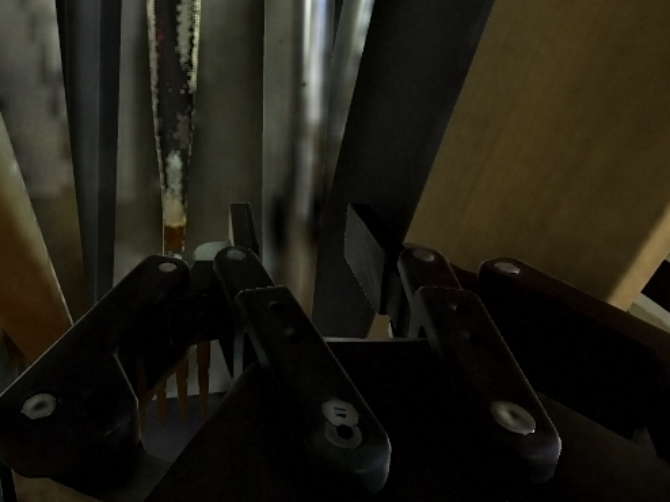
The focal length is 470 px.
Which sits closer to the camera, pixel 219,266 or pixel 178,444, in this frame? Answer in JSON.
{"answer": "pixel 219,266"}
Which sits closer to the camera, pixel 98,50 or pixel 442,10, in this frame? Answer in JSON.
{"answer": "pixel 98,50"}
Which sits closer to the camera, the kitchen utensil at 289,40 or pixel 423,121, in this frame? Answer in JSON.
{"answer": "kitchen utensil at 289,40"}
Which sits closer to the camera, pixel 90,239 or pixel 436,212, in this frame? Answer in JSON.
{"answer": "pixel 90,239"}
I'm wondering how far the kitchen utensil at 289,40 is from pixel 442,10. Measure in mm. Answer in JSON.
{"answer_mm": 46}
